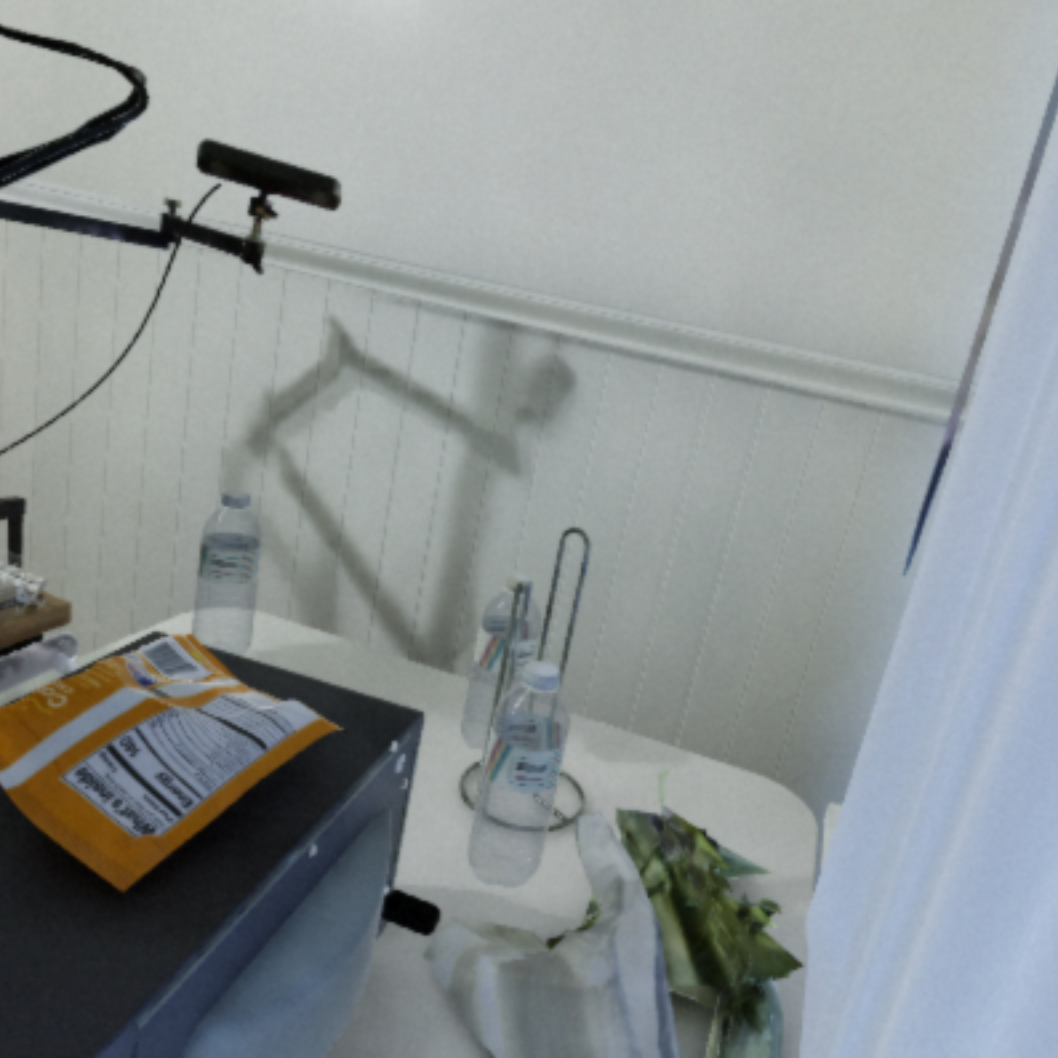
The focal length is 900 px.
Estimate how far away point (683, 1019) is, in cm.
66.1
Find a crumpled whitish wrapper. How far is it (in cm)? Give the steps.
Location: (489, 966)
Edges: (477, 1036), (657, 917)
Size in the image = √((657 - 477)² + (1036 - 917)²) = 216 px
True size ≈ 14.8 cm
Depth = focal length · true size / size in the image = 900 · 14.8 / 216 = 61.7 cm
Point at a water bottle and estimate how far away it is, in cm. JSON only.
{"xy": [214, 619], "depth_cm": 99.9}
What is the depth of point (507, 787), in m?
0.723
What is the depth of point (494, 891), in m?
0.751
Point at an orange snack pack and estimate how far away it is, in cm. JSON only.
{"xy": [121, 795], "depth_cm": 42.8}
